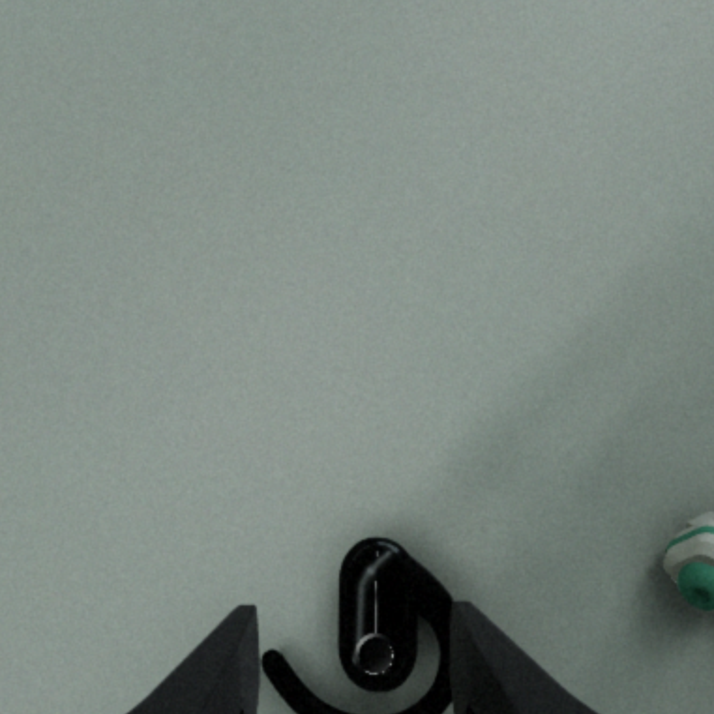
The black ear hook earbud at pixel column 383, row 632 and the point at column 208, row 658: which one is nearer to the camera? The point at column 208, row 658.
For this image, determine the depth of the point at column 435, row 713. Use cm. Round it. 14 cm.
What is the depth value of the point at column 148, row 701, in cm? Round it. 7 cm.
